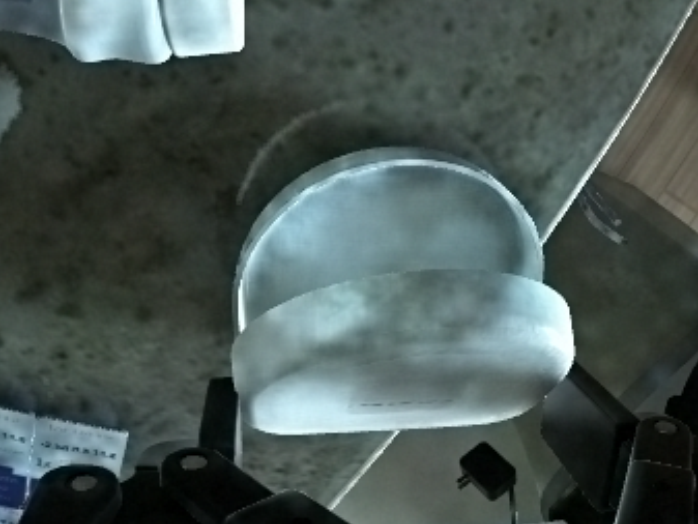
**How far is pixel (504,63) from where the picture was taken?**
6.0 inches

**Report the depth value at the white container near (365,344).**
4.7 inches

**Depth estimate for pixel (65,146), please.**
5.8 inches

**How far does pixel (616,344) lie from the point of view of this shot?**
29.1 inches

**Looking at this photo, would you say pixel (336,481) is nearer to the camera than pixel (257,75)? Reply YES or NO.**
NO

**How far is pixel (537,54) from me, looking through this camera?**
6.0 inches

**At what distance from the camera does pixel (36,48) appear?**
5.2 inches

